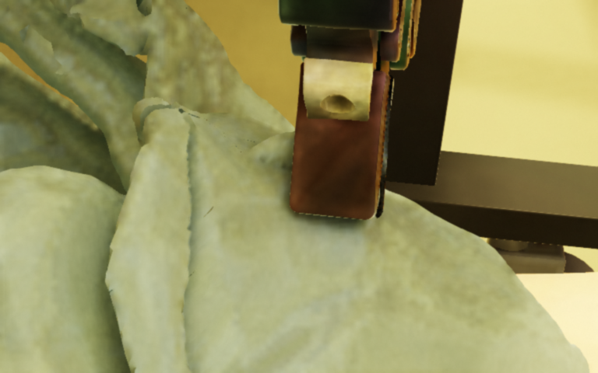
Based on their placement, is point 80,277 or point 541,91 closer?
point 80,277

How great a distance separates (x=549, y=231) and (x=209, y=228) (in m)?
0.818

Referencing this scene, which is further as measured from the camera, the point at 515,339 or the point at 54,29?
the point at 54,29

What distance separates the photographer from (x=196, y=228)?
43.4 centimetres

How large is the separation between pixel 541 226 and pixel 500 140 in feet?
1.316

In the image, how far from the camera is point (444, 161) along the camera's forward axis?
1269 millimetres

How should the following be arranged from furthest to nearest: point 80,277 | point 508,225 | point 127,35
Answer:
point 508,225 > point 127,35 > point 80,277

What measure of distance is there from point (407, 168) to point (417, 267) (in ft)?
2.548

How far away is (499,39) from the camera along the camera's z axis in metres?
1.802

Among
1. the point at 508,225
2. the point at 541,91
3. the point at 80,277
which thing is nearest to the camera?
the point at 80,277

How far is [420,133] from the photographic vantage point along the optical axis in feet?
3.994

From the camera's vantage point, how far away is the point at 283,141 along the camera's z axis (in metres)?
0.452

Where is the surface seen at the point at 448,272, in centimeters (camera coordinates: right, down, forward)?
(3.8, 2.2, 46.2)

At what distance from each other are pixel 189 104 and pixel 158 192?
0.099 meters

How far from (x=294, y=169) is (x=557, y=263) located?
2.740 ft

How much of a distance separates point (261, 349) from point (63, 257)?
0.170 feet

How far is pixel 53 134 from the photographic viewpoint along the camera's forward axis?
563 mm

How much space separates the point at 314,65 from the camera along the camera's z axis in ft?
1.415

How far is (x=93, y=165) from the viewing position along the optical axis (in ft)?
1.827

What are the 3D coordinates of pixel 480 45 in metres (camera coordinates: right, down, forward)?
(0.179, -0.139, 1.786)

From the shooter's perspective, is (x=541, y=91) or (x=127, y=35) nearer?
(x=127, y=35)

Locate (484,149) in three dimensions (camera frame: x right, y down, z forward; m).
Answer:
(0.165, -0.033, 1.604)

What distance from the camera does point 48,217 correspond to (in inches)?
16.96
